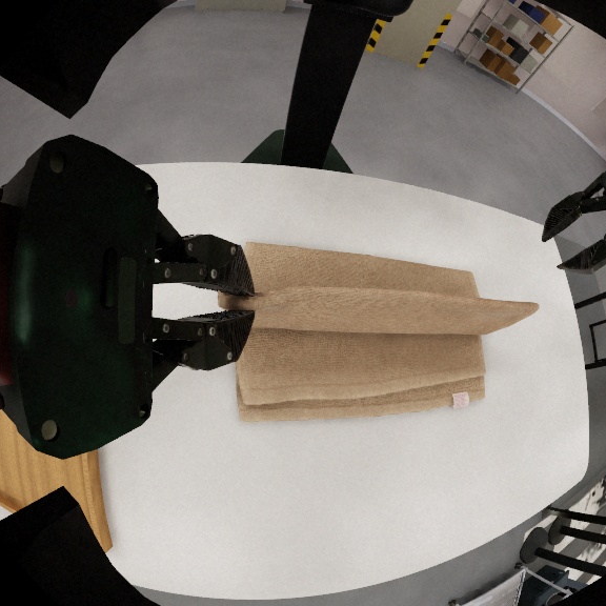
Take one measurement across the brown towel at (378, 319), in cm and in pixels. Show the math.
Actual size ≈ 19.6 cm
Opposite edges: (378, 256), (378, 416)
Size in pixels = 416 - 256 = 160 px
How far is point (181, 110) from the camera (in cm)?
132.2
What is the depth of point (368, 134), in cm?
161.1
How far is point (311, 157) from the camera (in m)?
0.845
